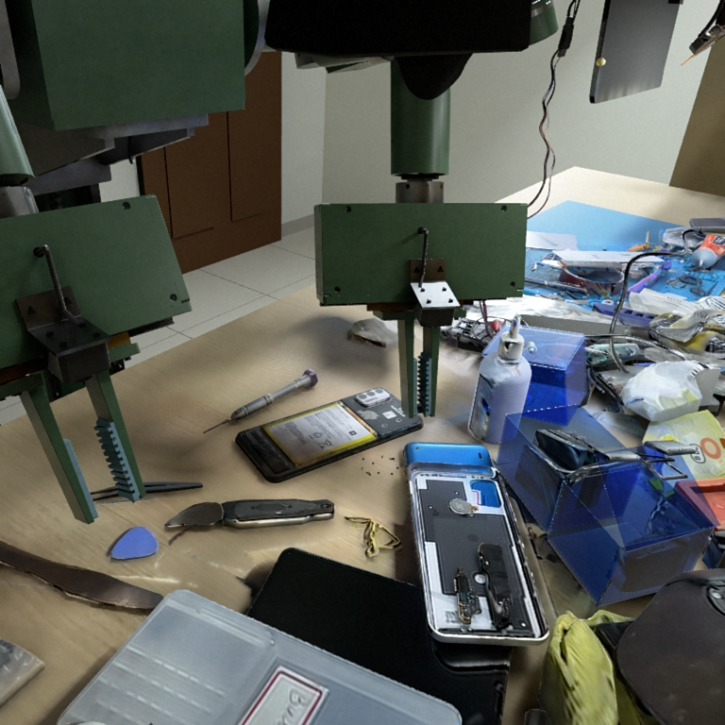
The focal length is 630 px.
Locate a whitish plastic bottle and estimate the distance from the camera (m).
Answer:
(503, 395), 0.552 m

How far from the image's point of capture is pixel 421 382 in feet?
1.642

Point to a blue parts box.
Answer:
(673,529)

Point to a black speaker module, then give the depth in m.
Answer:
[504,605], 0.397 m

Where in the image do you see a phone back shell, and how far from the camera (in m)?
[453,532], 0.461 m

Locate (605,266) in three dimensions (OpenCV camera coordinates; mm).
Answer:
(358, -141, 926)

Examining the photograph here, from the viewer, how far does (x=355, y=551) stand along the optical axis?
45.8 centimetres

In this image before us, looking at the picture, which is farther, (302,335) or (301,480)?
(302,335)

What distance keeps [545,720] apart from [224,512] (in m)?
0.256

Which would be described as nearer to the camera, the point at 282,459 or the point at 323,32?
the point at 323,32

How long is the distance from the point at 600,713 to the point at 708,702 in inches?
2.11

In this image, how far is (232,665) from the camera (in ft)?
1.101

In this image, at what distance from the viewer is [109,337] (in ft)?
1.011

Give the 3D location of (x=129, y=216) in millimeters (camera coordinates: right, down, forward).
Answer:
(-130, -82, 352)

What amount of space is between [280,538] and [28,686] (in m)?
0.177

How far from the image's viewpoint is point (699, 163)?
59.09 inches

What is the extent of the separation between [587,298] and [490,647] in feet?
2.048

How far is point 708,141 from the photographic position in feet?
4.835

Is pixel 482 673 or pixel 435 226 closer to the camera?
pixel 482 673

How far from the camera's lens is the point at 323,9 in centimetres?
14.7

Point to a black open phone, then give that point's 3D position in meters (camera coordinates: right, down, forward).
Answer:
(285, 443), at (-0.067, 0.071, 0.549)

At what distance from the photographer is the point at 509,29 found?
21.5 cm
